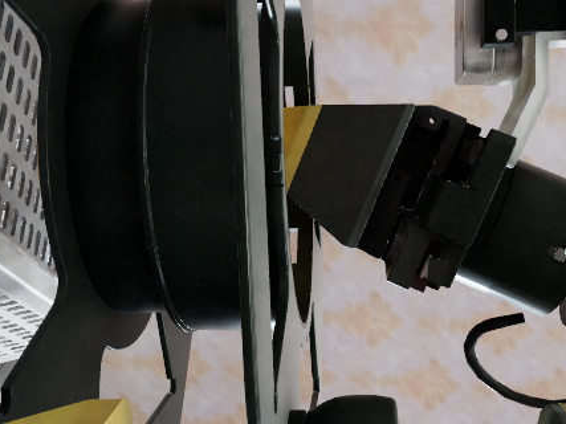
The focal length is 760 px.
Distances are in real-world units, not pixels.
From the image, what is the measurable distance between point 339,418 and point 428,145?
14.1 cm

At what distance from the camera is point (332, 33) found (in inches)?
24.95

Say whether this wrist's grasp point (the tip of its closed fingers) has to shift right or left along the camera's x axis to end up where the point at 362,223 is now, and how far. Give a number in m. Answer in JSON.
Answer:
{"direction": "right", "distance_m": 0.025}

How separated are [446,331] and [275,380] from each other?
59.7cm

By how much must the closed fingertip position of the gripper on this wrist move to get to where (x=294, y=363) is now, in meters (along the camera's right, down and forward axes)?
(-0.003, 0.016, 0.123)

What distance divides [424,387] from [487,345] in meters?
0.078

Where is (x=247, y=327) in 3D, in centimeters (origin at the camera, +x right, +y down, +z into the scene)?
(-0.7, 2.2, 14.3)

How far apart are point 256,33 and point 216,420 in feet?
2.300

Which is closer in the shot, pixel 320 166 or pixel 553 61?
pixel 320 166

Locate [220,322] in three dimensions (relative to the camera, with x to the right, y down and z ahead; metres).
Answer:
(-0.020, 0.036, 0.244)

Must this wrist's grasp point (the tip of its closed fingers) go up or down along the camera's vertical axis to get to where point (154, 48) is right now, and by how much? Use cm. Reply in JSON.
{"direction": "up", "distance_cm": 7.5}

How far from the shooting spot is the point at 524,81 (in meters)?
0.315

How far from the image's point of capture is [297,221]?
32.2 cm

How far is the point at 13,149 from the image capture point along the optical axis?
29.3cm

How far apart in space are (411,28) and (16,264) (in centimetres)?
42.4

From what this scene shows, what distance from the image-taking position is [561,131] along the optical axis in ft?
2.144

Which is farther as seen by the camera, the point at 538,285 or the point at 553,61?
the point at 553,61

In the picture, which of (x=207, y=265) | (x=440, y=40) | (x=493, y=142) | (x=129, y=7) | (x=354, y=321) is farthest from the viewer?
(x=354, y=321)

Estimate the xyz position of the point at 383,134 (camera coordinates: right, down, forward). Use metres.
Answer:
(0.038, -0.030, 0.290)

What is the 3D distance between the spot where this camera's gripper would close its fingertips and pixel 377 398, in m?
0.103

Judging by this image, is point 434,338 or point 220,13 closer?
point 220,13

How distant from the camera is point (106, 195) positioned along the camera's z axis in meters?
0.220

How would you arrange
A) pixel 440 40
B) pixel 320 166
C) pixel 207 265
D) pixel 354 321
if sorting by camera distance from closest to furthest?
pixel 207 265
pixel 320 166
pixel 440 40
pixel 354 321

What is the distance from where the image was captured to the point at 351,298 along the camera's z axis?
2.418 feet

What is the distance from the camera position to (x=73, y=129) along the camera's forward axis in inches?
8.63

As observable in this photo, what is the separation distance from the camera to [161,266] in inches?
8.73

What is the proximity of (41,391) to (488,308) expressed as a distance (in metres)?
0.595
